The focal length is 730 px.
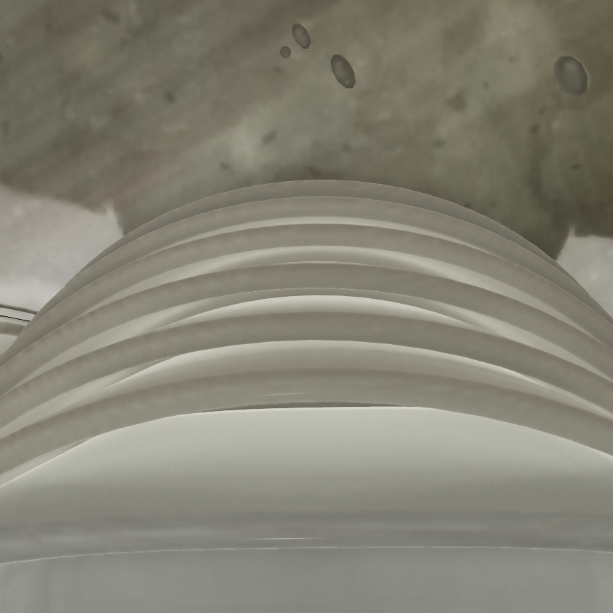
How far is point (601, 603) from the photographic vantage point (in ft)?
0.243

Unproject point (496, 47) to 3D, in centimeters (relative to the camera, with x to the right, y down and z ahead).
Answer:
(3.5, -4.8, 13.3)

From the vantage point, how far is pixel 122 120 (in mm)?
141

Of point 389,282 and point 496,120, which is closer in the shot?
point 389,282

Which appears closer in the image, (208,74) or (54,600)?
(54,600)

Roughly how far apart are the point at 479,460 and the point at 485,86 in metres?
0.105

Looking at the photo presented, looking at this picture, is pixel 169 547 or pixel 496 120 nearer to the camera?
pixel 169 547

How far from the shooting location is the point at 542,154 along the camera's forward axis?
0.140 meters

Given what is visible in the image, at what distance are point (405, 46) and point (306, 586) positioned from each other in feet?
0.321

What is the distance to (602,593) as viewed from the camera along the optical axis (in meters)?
0.074

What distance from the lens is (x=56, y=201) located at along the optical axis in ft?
0.487

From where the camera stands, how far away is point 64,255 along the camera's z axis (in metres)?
0.153

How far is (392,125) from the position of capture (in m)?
0.139

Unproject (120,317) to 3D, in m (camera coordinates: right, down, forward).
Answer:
(-0.016, 0.001, 0.064)

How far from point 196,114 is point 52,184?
0.109 ft

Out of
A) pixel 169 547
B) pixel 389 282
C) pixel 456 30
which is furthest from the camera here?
pixel 456 30

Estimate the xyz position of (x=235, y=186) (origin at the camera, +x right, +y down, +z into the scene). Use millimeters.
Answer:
(-14, -24, 145)

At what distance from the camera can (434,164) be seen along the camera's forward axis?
0.142 metres

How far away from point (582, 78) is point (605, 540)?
0.111 m

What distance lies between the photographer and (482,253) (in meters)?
0.071

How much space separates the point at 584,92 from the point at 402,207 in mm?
71

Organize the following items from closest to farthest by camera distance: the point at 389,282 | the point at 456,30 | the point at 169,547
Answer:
the point at 169,547 → the point at 389,282 → the point at 456,30
